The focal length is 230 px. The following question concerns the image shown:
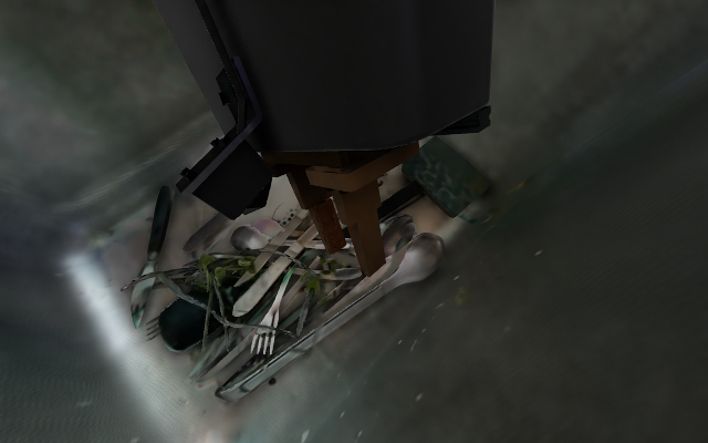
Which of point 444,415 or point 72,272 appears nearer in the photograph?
point 444,415

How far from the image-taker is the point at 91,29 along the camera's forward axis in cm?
20.8

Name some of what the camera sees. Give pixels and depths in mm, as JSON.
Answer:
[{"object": "spoon", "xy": [258, 240], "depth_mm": 295}, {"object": "dark green sponge", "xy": [433, 172], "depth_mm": 314}, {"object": "knife", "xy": [158, 239], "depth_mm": 295}]

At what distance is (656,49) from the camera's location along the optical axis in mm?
150

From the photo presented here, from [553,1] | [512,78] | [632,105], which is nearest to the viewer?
[632,105]

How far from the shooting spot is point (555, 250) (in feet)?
0.356

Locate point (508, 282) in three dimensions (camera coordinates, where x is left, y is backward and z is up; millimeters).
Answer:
(-82, -121, -33)

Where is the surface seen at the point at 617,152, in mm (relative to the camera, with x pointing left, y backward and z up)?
(-160, -139, 42)

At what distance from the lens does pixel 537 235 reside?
0.139 metres

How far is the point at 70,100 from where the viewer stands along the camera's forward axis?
0.746ft

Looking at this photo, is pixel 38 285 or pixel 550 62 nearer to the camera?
pixel 550 62

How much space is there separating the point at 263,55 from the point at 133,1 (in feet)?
0.940

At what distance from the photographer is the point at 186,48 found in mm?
106

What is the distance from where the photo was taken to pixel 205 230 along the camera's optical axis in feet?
1.004

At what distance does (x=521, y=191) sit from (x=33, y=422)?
462 mm

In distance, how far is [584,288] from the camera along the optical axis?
0.251 ft

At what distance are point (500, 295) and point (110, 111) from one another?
403 mm

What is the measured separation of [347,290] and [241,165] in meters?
0.226
